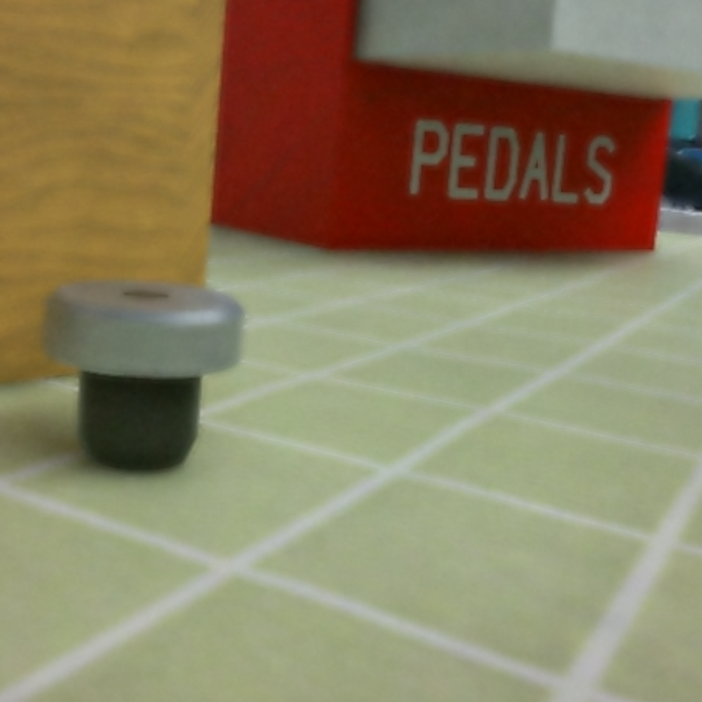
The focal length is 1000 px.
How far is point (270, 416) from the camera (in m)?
0.183
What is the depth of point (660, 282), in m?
0.437
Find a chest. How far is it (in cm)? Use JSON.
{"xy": [394, 48], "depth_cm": 43.2}
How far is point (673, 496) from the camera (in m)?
0.154
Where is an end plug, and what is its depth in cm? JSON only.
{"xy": [138, 375], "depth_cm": 13.7}
